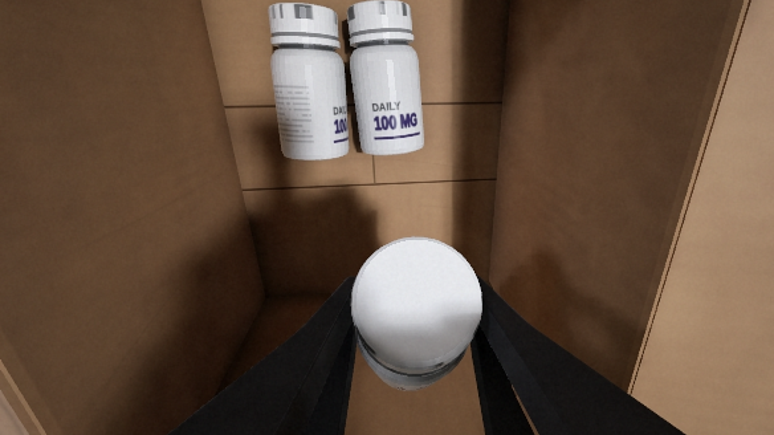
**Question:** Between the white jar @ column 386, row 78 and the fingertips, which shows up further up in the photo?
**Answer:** the white jar @ column 386, row 78

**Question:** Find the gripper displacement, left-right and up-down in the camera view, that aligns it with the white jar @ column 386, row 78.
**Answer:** left by 1.1cm, then up by 5.4cm

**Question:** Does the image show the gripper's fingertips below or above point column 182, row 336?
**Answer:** above

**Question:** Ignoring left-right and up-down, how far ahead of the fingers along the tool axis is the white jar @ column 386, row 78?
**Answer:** approx. 9.8cm

